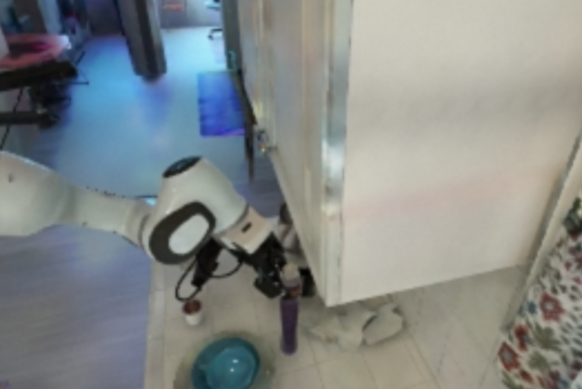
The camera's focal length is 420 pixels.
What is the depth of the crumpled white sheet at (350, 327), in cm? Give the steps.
Actual span ≈ 21.8 cm
Endpoints: (315, 327), (402, 327)
Span in the image = 402 − 315 = 87 px
Distance from the camera = focal length × actual span ÷ span in the image = 420 × 21.8 ÷ 87 = 105.2 cm
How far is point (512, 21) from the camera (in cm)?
39.6
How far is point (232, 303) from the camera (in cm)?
110.5
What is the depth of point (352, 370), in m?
0.956
